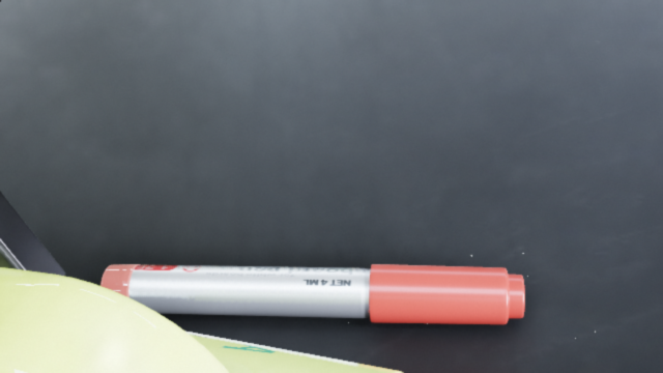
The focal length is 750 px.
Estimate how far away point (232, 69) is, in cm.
40.1
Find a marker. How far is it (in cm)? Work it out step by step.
Pixel: (257, 290)
Endpoints: (235, 266), (235, 314)
Apparent size = 314 - 266 = 48 px
Real size ~ 1.6 cm
Distance from the camera = focal length * real size / apparent size = 750 * 1.6 / 48 = 25.0 cm
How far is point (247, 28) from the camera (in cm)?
44.0
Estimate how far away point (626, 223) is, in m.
0.282
